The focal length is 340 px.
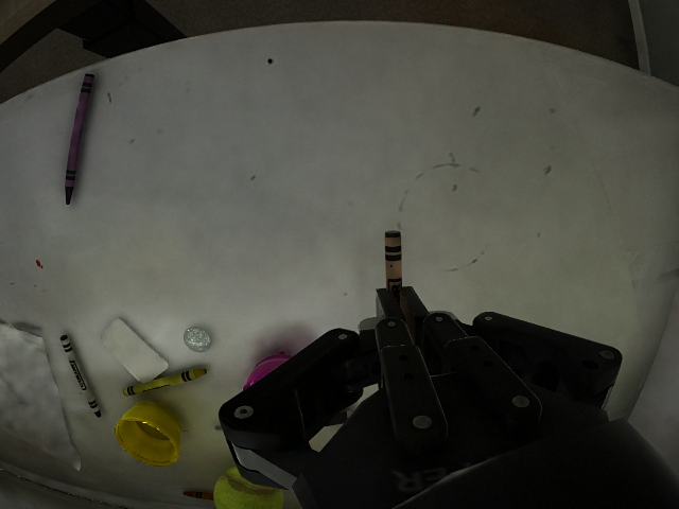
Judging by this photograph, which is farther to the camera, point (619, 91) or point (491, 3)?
point (491, 3)

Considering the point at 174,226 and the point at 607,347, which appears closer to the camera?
the point at 607,347

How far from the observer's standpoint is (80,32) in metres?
0.315

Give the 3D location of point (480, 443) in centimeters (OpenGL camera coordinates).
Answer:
(3.3, -4.4, -6.7)

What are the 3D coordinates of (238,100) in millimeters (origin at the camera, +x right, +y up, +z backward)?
(-62, 94, -189)

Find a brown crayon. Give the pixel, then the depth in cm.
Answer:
[394, 283], 16.1 cm

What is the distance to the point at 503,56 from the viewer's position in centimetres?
19.1

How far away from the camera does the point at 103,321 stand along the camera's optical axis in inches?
8.79

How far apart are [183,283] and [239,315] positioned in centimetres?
4.5

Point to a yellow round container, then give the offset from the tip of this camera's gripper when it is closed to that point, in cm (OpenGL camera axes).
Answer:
[150,432], offset (-20.0, -13.6, -8.0)

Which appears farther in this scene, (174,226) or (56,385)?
(56,385)

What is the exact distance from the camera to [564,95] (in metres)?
0.201

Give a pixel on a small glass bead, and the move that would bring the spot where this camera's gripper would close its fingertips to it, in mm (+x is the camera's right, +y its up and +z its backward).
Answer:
(196, 337), offset (-128, -32, -51)

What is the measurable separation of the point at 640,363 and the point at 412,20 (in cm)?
109.9

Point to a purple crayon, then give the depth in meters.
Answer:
[89, 82], 0.167 meters

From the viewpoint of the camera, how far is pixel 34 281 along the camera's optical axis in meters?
0.208

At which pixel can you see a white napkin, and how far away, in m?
[27,360], 0.223 m

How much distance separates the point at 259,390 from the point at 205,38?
0.666 feet

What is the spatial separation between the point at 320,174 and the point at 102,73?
0.560ft

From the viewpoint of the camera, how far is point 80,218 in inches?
7.84

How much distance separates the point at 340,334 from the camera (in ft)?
0.395

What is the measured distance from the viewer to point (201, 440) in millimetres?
263
